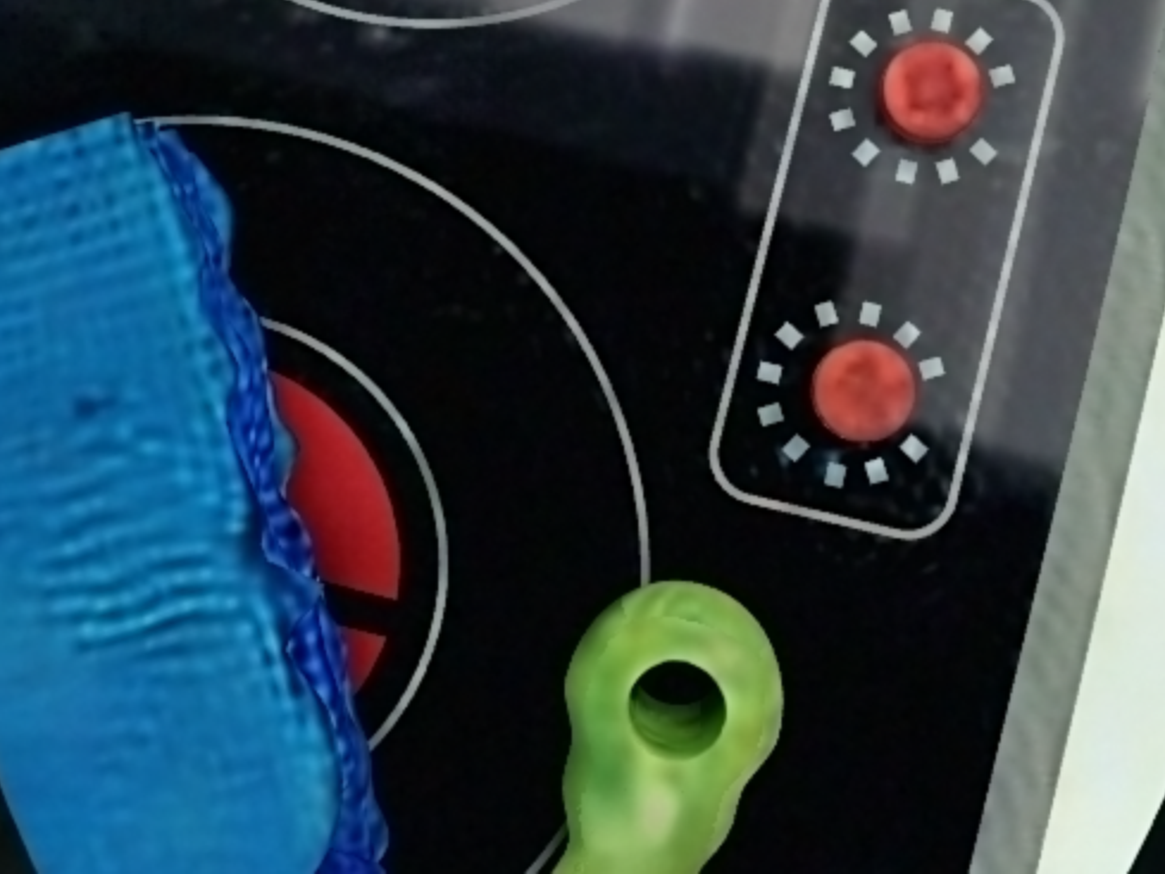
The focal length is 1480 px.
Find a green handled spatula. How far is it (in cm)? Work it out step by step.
Pixel: (644, 777)
Edges: (571, 724), (778, 737)
Size in the image = √((778 - 571)² + (737 - 724)²) = 207 px
True size ≈ 2.2 cm
Depth = focal length × true size / size in the image = 1480 × 2.2 / 207 = 15.7 cm
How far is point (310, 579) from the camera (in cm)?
16.6
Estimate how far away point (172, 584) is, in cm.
16.7
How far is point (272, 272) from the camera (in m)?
0.18
